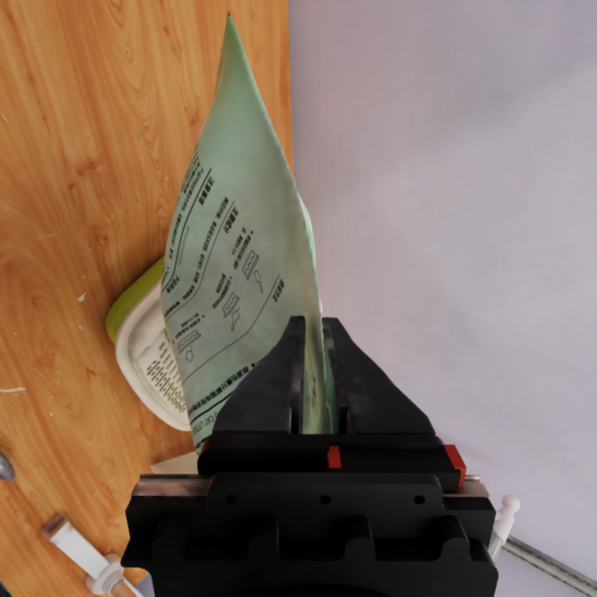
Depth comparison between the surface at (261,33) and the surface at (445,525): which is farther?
Of the two, the surface at (261,33) and the surface at (445,525), the farther is the surface at (261,33).
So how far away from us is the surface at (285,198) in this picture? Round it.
The surface at (285,198) lies at roughly 19 centimeters from the camera.
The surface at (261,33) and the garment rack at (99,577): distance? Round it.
The segment joining the surface at (261,33) and the garment rack at (99,577) has a length of 94 centimeters.
